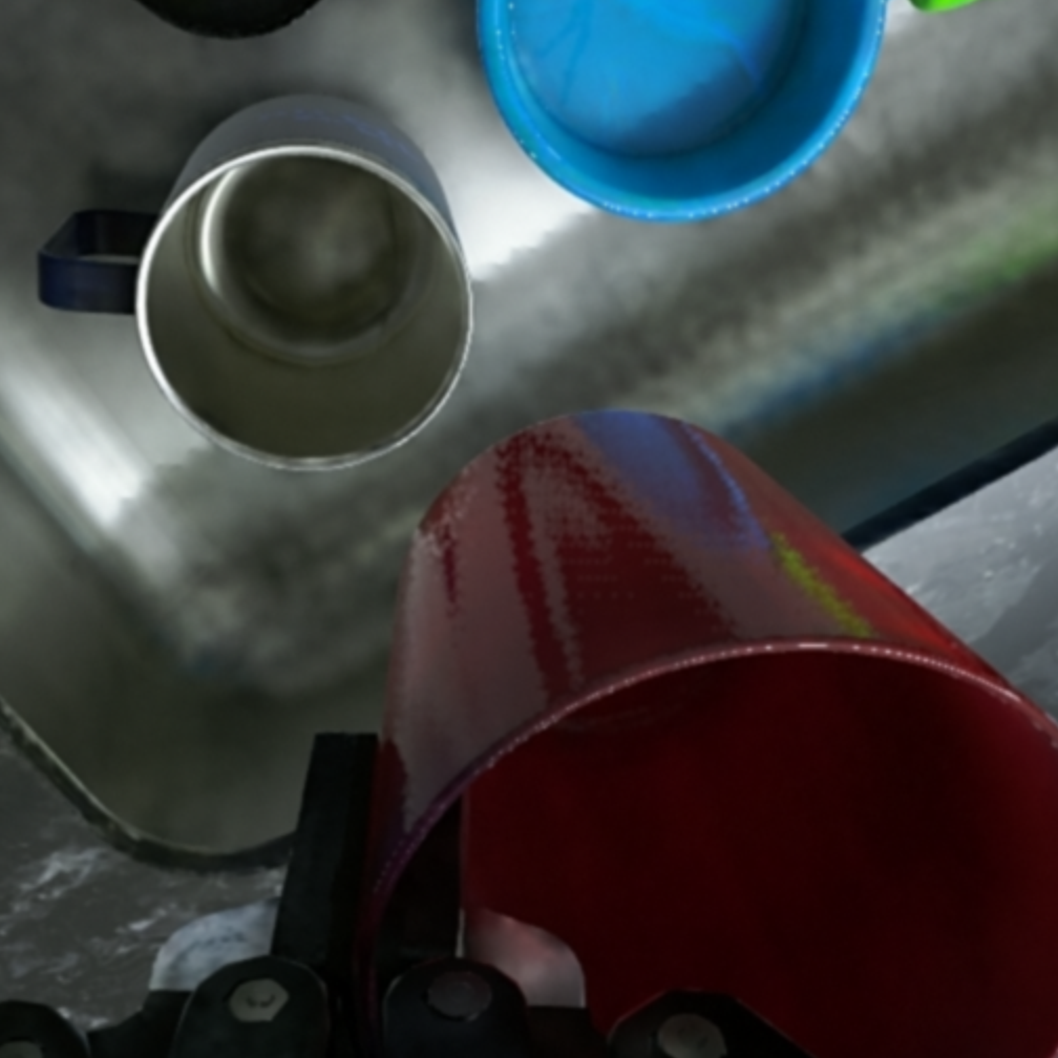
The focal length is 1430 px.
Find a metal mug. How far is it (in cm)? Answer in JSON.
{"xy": [320, 328], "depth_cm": 46.8}
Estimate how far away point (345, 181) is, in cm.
44.8
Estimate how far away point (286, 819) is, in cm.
43.6
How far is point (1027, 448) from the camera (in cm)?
37.4
